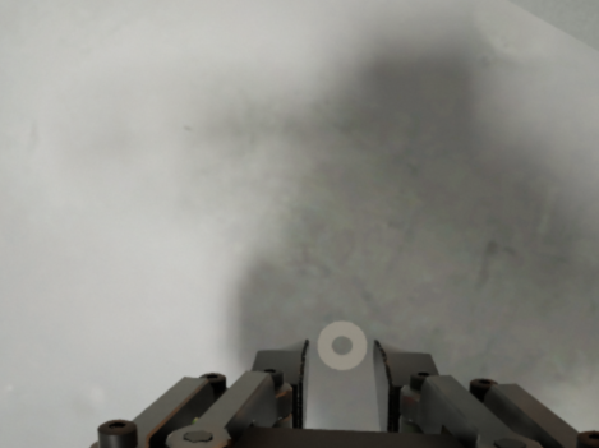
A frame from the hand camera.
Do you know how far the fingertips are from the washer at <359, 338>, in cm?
0.9 centimeters
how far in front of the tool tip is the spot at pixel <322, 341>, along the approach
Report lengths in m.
0.007 meters
